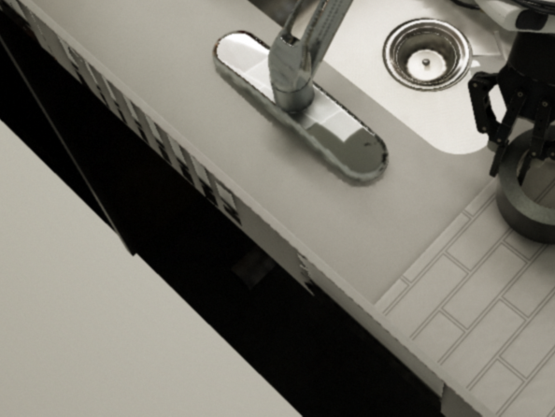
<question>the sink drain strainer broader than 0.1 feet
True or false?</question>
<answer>true</answer>
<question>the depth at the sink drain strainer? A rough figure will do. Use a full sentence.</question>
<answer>Seen from the camera, the sink drain strainer lies at a depth of 5 feet.</answer>
